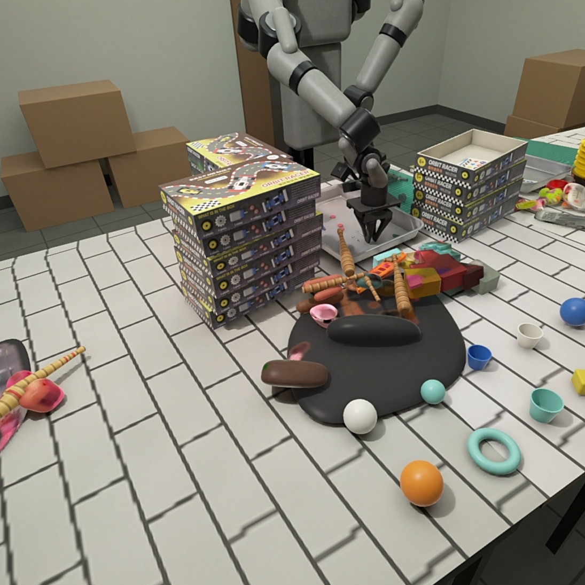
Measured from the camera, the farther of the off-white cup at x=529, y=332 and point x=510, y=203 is point x=510, y=203.
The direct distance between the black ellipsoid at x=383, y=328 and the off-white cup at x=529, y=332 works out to 10 inches.
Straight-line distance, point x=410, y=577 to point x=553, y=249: 30 inches.
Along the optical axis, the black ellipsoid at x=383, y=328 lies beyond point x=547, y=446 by 5 inches.
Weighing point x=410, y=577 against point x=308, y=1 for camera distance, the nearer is point x=410, y=577.
